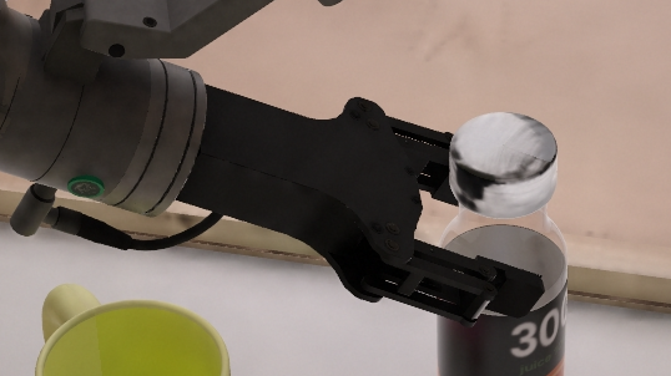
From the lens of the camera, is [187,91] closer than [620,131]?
Yes

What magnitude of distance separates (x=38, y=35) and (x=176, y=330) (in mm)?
190

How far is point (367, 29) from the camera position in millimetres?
1465

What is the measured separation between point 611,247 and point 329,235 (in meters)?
0.255

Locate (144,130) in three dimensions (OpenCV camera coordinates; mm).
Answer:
(-69, -21, 1059)

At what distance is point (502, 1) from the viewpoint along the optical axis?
4.850 feet

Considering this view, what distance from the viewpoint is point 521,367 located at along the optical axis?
1161mm

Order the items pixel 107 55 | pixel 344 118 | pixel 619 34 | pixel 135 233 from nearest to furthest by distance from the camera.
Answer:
pixel 107 55 → pixel 344 118 → pixel 135 233 → pixel 619 34

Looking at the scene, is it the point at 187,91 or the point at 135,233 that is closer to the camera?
the point at 187,91

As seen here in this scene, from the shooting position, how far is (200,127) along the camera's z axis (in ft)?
3.506

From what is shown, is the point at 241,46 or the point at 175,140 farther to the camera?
the point at 241,46

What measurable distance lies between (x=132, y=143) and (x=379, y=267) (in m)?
0.112

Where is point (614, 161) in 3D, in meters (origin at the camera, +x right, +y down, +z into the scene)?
(0.132, -0.013, 1.388)

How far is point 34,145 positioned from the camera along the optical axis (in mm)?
1049

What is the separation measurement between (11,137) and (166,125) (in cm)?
5.7

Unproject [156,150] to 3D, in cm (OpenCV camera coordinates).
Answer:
(-6.5, -1.4, 106.2)

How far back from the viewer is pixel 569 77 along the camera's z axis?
1.433m

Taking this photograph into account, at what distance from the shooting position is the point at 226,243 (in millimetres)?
1353

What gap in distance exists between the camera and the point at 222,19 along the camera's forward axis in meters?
1.032

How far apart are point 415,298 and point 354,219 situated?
0.039 meters

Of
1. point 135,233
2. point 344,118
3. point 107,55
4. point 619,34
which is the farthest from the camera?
point 619,34

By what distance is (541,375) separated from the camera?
1.170 meters

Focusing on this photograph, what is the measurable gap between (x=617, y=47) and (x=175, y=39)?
458 mm
